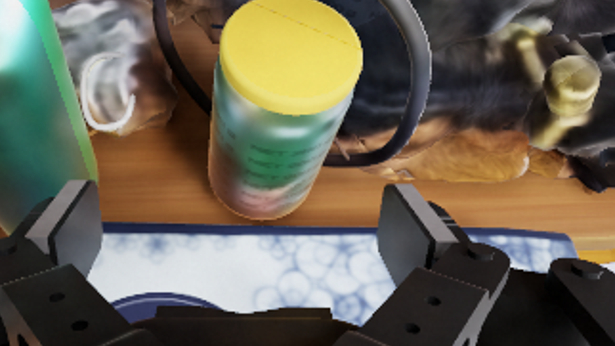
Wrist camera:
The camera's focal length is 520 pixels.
In the real scene, pixel <10, 35> and the jar at <256, 186> are separated by 14.5 cm, point to point.
The 3D distance between pixel <155, 8> and pixel <398, 167> comes to 18.2 cm.
From where the picture was taken, the jar at <256, 186> is about 27.8 cm away.
Measured from the camera, pixel <207, 29> is 38.5 cm away.
Of pixel <398, 167> and pixel <524, 272>, the camera is closer to pixel <524, 272>.
Out of pixel <10, 35> and pixel <155, 8>, closest to the camera is pixel <10, 35>.
From the viewpoint of this photo, pixel <69, 281> is 8.0 cm away.
